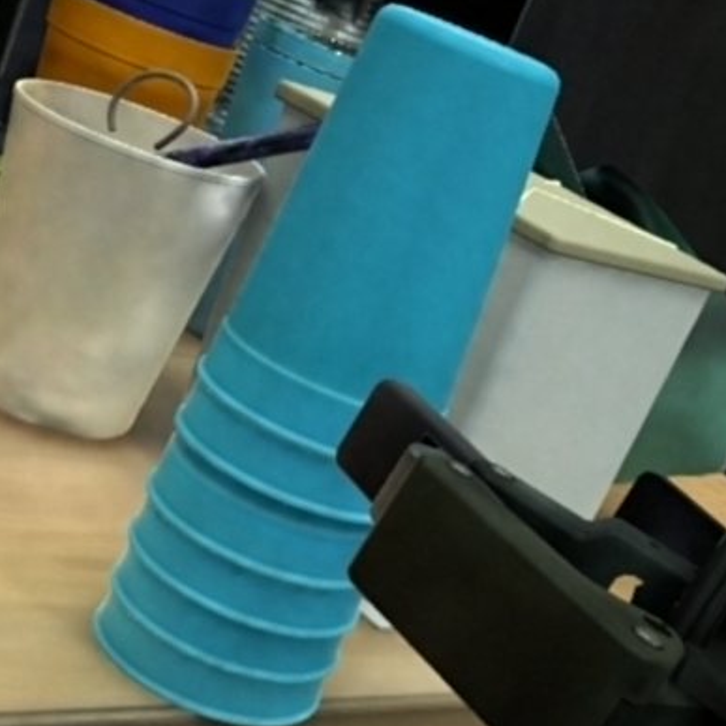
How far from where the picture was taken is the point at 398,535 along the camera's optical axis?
28.2 cm

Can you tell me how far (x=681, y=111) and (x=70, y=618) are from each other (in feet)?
3.127

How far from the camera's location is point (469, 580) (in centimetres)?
27.1

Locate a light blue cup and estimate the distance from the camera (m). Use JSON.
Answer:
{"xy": [406, 214], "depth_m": 0.439}

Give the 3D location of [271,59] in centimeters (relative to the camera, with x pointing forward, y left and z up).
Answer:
(80.3, 4.5, 14.7)

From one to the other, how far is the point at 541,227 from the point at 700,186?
2.652ft

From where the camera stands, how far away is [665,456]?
77.5 cm

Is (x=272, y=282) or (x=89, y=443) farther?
(x=89, y=443)

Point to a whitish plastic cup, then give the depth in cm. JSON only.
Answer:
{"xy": [121, 242], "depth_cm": 60.2}

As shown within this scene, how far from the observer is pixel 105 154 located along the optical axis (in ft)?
1.933

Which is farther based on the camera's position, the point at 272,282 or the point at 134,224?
the point at 134,224

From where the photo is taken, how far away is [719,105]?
132.2 centimetres

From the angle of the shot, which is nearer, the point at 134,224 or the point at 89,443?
the point at 134,224

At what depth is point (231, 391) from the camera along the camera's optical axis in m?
0.457

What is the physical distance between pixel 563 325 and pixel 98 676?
21.0 centimetres

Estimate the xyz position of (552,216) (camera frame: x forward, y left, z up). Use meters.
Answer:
(0.587, -0.067, 0.052)

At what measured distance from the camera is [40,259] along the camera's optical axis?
608mm

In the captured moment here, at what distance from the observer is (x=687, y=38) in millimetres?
1336

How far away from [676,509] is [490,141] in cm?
11.3
